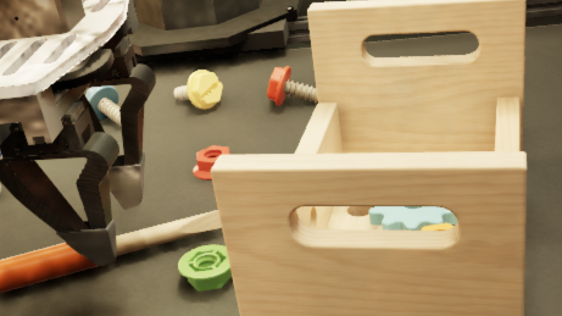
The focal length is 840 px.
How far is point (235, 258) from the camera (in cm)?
36.5
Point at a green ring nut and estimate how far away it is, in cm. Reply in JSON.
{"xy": [199, 264], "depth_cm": 49.7}
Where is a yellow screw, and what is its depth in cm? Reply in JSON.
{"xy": [201, 83], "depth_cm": 70.1}
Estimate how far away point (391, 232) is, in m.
0.352
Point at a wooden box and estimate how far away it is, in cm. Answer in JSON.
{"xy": [349, 273], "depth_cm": 35.5}
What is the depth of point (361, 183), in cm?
33.0
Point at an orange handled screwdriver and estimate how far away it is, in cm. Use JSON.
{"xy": [40, 271], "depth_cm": 51.2}
